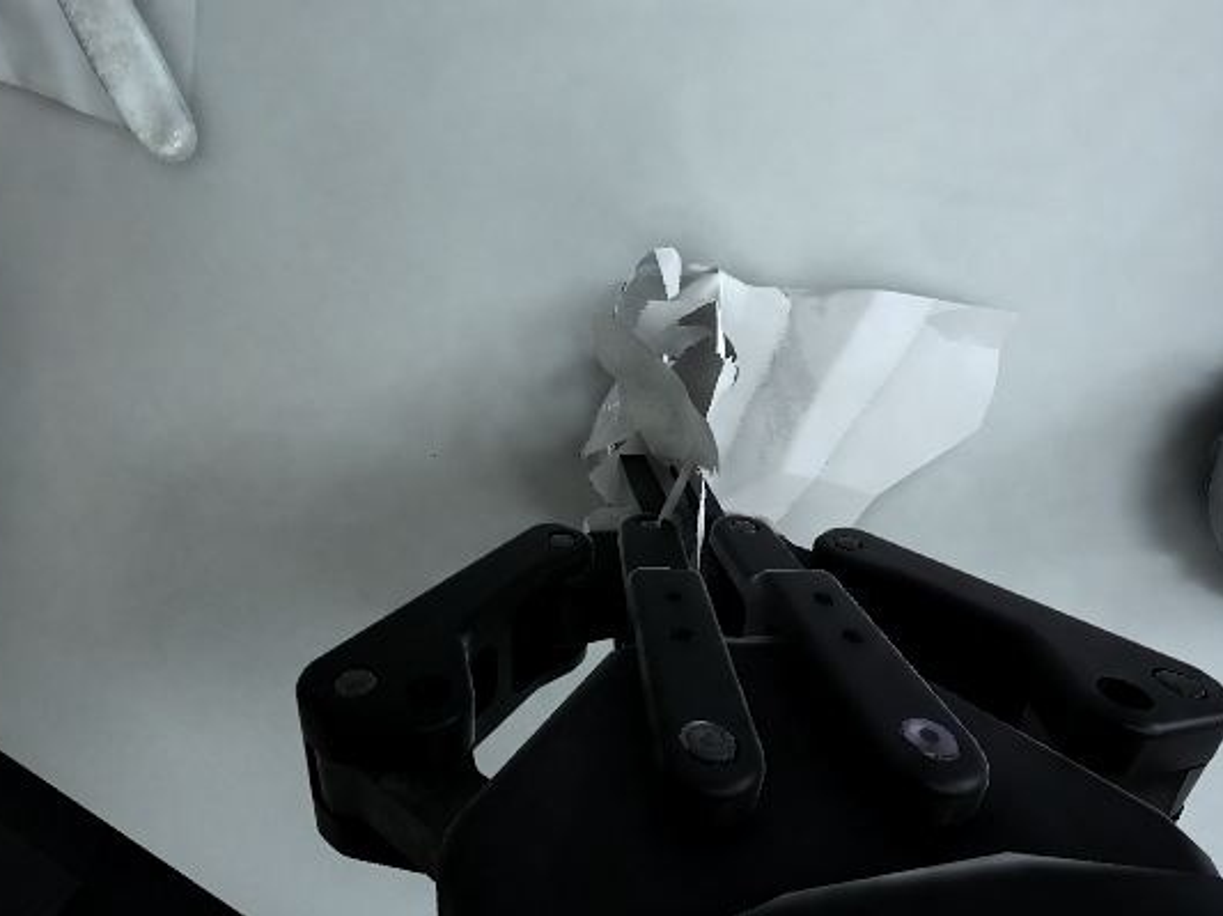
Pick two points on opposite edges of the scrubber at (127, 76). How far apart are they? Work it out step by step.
True size ≈ 2.4 cm
Opposite edges: (103, 89), (162, 58)
Apparent size = √((162 − 103)² + (89 − 58)²) = 67 px
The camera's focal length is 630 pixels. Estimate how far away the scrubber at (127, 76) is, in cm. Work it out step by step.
Distance from the camera = focal length × true size ÷ apparent size = 630 × 2.4 ÷ 67 = 22.6 cm
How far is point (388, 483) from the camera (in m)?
0.273
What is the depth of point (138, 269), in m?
0.275
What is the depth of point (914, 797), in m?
0.068
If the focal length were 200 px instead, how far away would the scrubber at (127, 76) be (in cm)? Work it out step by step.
Distance from the camera = focal length × true size ÷ apparent size = 200 × 2.4 ÷ 67 = 7.2 cm
